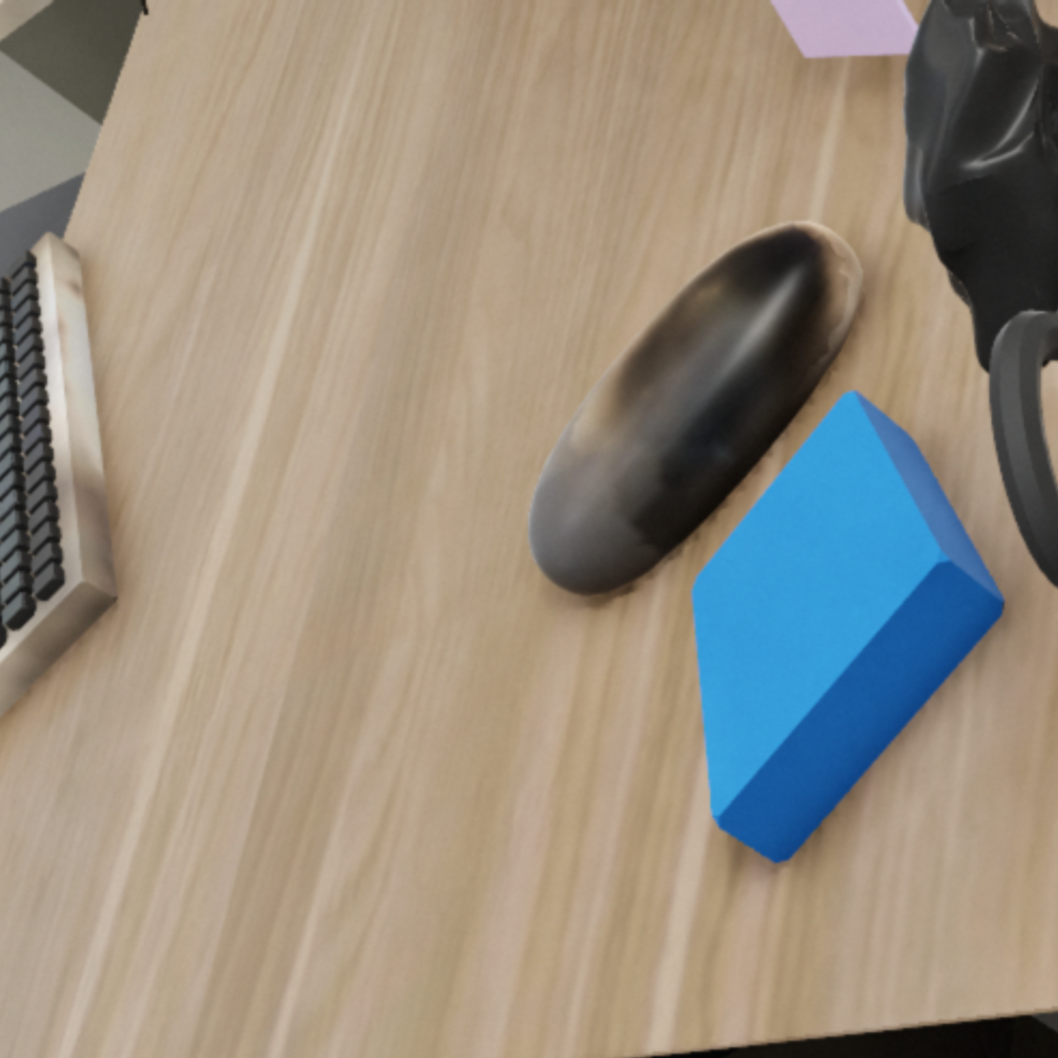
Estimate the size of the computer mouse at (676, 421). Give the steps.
Physical size ≈ 14.4 cm
Endpoints: (545, 575), (836, 235)
Size in pixels = √((836 − 545)² + (575 − 235)²) = 448 px
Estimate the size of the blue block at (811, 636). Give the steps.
Physical size ≈ 10.7 cm
Endpoints: (706, 763), (939, 484)
Size in pixels = √((939 − 706)² + (763 − 484)²) = 363 px
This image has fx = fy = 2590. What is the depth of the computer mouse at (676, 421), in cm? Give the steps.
Depth = focal length × physical size ÷ size in pixels = 2590 × 14.4 ÷ 448 = 83.2 cm
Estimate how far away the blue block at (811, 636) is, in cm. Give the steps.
Depth = focal length × physical size ÷ size in pixels = 2590 × 10.7 ÷ 363 = 76.3 cm
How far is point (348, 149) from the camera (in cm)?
113.3
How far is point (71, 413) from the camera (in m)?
1.17
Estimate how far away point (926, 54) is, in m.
0.53
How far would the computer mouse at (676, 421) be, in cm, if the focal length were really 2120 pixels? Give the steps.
Depth = focal length × physical size ÷ size in pixels = 2120 × 14.4 ÷ 448 = 68.1 cm
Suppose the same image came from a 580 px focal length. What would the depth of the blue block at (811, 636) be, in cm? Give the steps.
Depth = focal length × physical size ÷ size in pixels = 580 × 10.7 ÷ 363 = 17.1 cm
